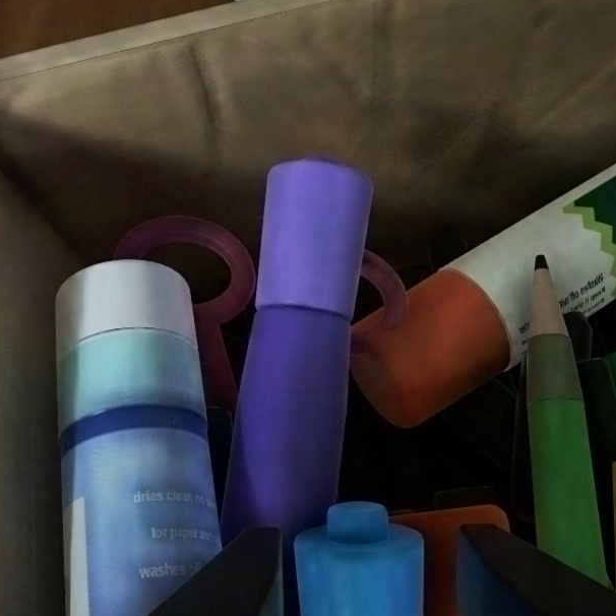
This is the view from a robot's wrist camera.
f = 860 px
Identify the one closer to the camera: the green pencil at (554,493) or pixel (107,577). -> Pixel (107,577).
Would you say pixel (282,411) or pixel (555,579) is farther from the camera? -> Pixel (282,411).
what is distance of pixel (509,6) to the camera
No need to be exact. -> 14 centimeters.
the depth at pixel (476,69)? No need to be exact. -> 16 centimeters.
